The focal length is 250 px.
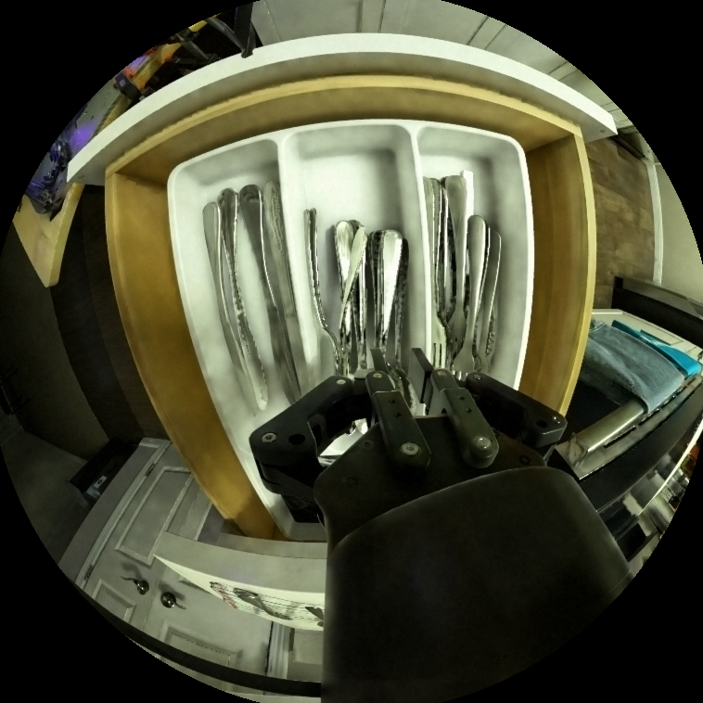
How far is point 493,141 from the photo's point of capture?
12.6 cm

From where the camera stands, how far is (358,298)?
7.77 inches

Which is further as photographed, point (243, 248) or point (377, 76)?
point (243, 248)

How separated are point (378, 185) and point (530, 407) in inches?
7.57

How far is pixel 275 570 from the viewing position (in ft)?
0.522

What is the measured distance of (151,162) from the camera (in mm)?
108

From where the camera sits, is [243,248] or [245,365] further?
[245,365]

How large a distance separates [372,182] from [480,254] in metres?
0.109

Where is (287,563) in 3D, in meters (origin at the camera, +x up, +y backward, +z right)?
(-0.196, -0.168, -0.059)

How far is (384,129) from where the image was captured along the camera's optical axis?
0.421ft

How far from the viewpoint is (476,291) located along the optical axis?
18.8 centimetres

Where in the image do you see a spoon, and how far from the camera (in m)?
[394, 243], 0.181 m

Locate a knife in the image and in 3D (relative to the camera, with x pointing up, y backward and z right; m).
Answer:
[210, 210], at (0.123, -0.170, -0.123)

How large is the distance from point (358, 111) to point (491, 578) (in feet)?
0.718

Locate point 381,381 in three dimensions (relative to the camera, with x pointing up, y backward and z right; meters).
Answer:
(-0.014, -0.118, 0.014)

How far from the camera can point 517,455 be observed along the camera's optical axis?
7.1cm

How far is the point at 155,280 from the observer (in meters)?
0.164

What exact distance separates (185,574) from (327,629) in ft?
1.009

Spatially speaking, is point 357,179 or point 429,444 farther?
point 357,179

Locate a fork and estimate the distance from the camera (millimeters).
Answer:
(488,309), 200 millimeters
